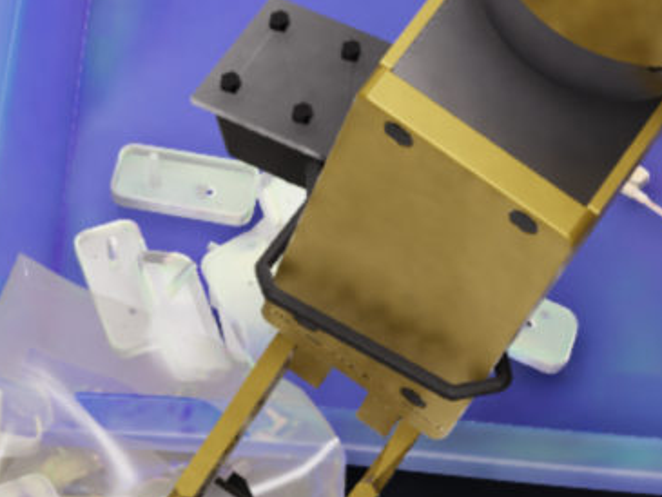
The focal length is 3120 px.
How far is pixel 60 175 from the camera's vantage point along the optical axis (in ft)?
3.003

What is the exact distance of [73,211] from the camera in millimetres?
911

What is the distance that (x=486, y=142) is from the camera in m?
0.468

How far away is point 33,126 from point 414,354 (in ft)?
1.306

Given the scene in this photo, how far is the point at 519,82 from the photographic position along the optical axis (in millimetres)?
473

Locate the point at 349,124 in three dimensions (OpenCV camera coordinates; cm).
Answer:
(0.3, -1.9, 47.7)

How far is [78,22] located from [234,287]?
124 mm

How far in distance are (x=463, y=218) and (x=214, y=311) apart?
418 mm

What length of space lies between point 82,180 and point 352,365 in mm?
383

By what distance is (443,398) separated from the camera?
0.520 m

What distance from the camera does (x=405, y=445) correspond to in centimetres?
55.9

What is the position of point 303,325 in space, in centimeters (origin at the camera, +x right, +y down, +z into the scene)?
(-0.5, 1.3, 54.3)

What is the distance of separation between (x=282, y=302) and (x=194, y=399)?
0.318 m

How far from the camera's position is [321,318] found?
1.727ft

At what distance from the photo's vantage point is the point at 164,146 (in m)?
0.923

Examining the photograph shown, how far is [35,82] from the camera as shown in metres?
0.913

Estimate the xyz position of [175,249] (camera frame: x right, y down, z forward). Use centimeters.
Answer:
(-4.5, 0.0, 90.4)
